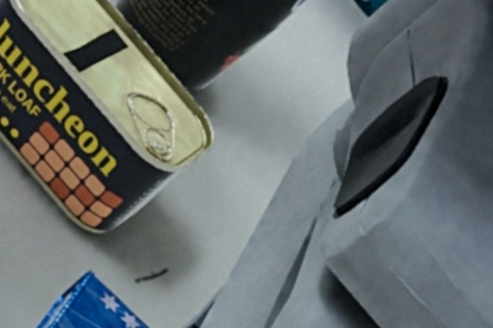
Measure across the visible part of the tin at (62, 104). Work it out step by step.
True size: about 7.2 cm
Opposite edges: (10, 149), (141, 37)
Size in pixels = sqrt((141 - 10)^2 + (149 - 37)^2) = 172 px
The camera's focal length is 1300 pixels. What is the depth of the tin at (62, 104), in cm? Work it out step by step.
Distance = focal length * true size / size in pixels = 1300 * 7.2 / 172 = 54.4 cm
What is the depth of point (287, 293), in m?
0.282
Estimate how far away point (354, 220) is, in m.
0.214
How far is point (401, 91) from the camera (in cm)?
24.4
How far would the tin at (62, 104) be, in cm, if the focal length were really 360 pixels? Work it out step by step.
Distance = focal length * true size / size in pixels = 360 * 7.2 / 172 = 15.1 cm
